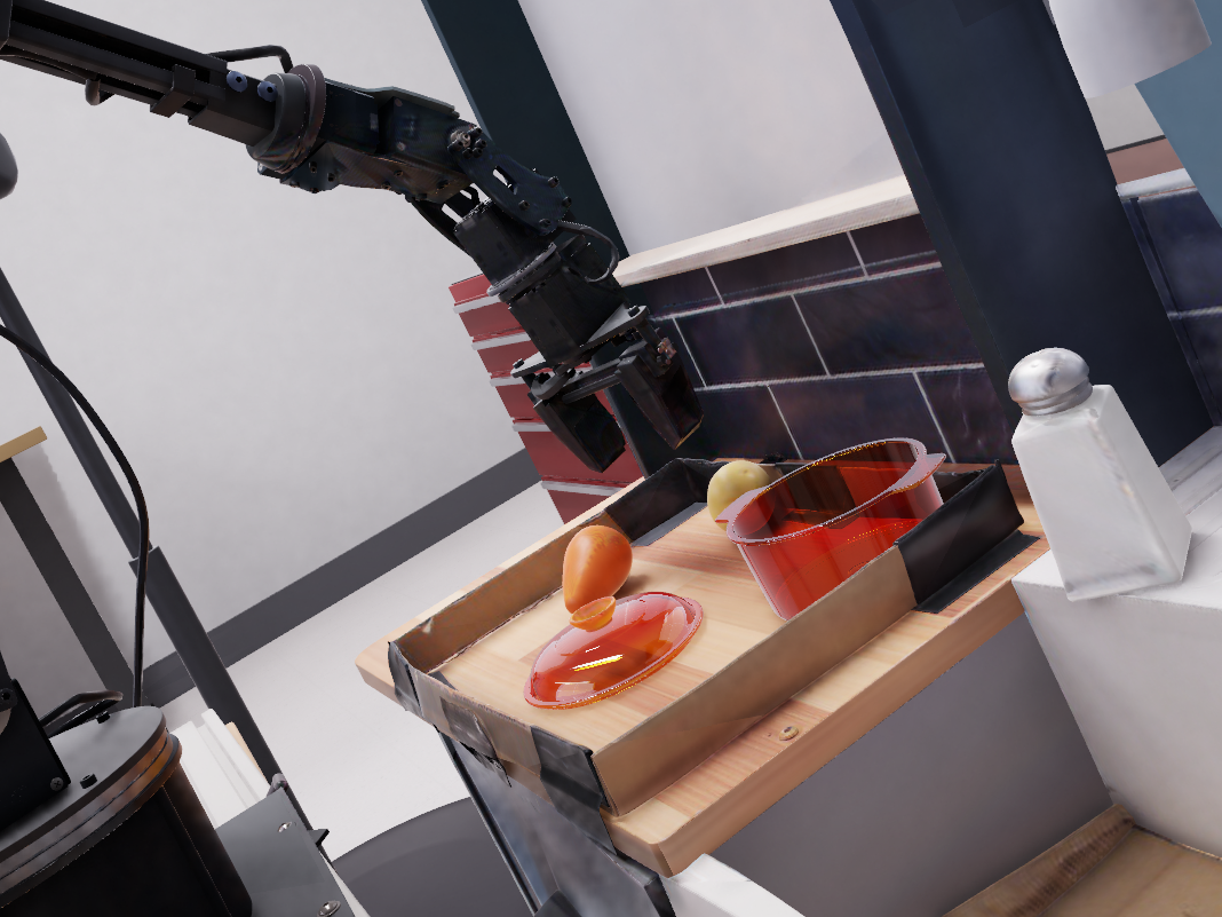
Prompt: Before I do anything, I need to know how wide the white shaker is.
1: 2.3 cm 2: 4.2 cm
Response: 2

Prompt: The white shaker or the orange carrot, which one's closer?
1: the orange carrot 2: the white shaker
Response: 2

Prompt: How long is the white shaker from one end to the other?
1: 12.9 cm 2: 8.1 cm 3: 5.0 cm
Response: 2

